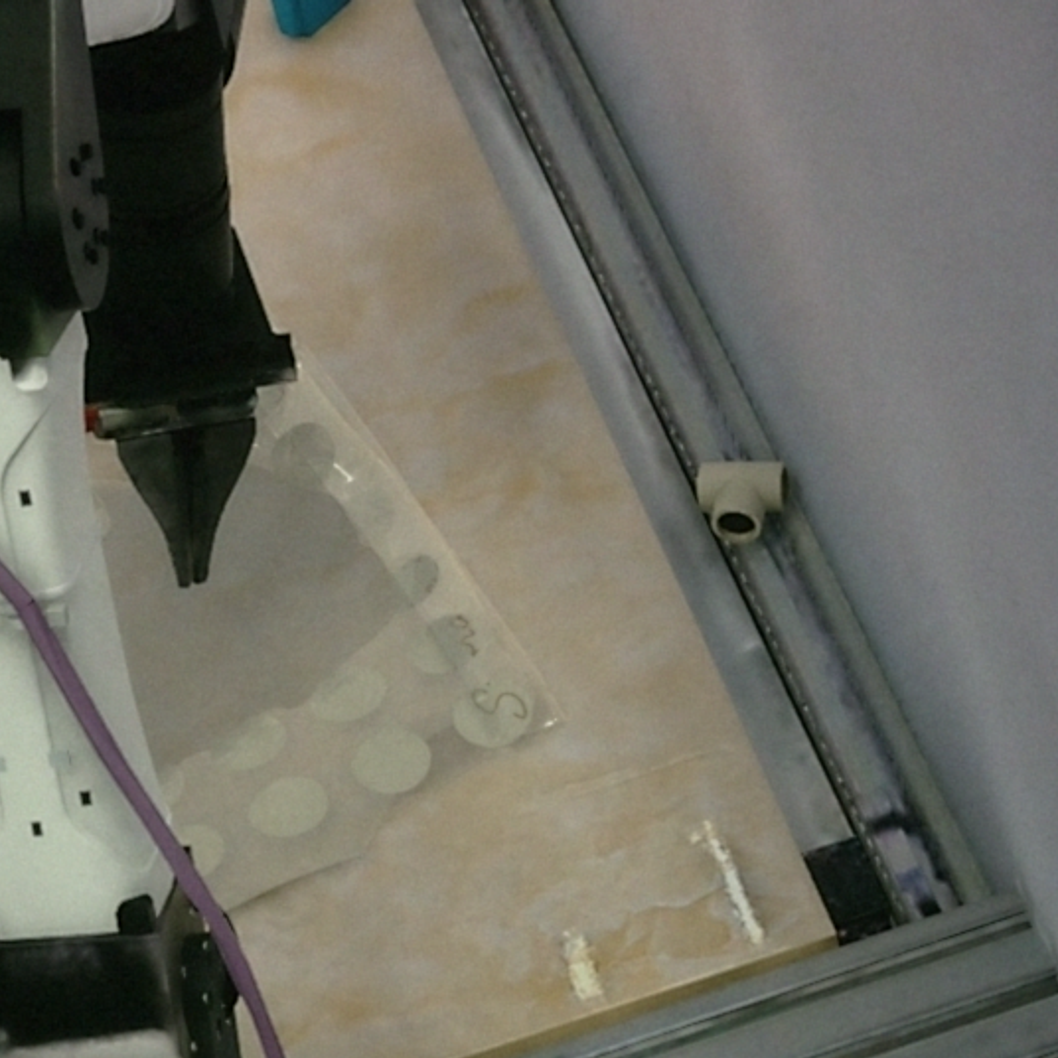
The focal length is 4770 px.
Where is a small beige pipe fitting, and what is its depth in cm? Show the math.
Location: (733, 496)
Edges: (698, 502), (789, 502)
Size in pixels = 789 - 698 = 91 px
Physical size: about 3.5 cm
Depth = focal length * physical size / size in pixels = 4770 * 3.5 / 91 = 183.5 cm
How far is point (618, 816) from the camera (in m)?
1.702
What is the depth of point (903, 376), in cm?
151.2
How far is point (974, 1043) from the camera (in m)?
1.593
